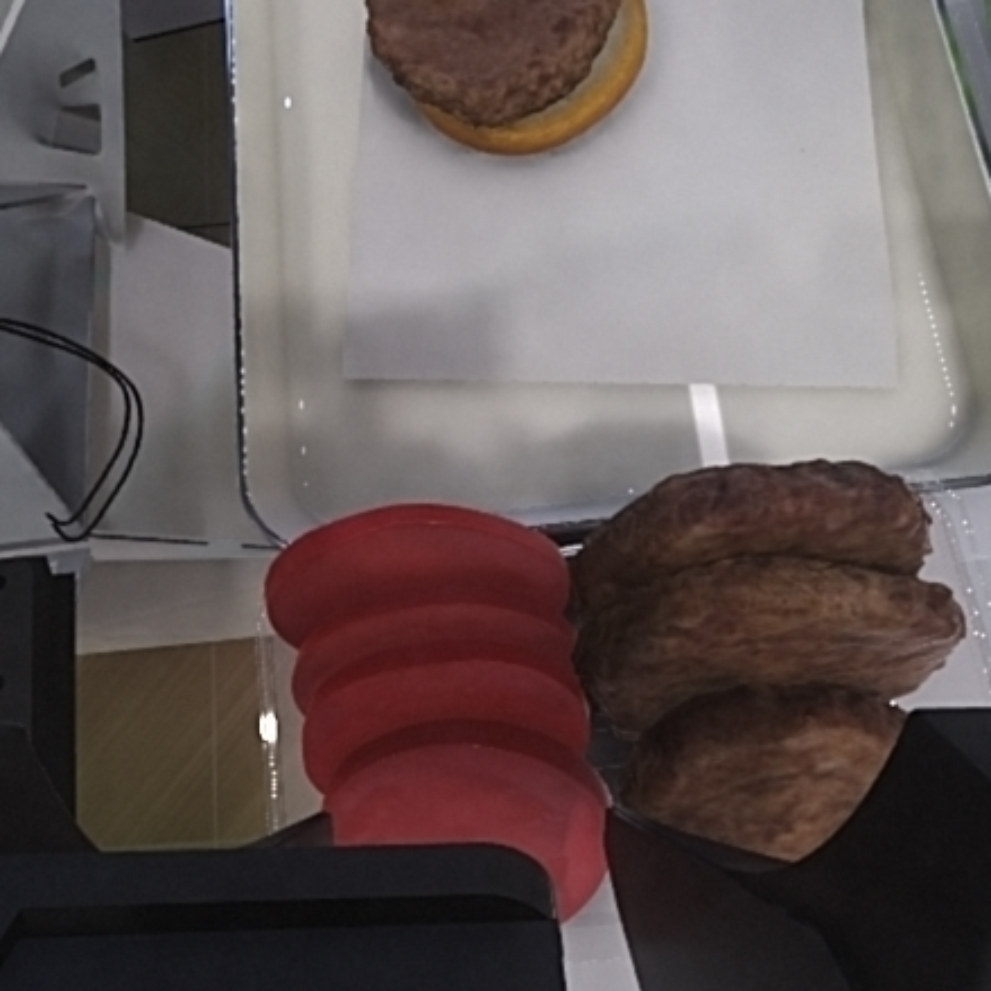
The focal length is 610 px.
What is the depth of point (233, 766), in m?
1.014
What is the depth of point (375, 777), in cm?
16.3
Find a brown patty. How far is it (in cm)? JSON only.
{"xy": [624, 649], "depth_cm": 14.6}
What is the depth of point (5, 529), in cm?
46.0
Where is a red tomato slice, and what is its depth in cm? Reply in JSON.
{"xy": [540, 691], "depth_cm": 16.3}
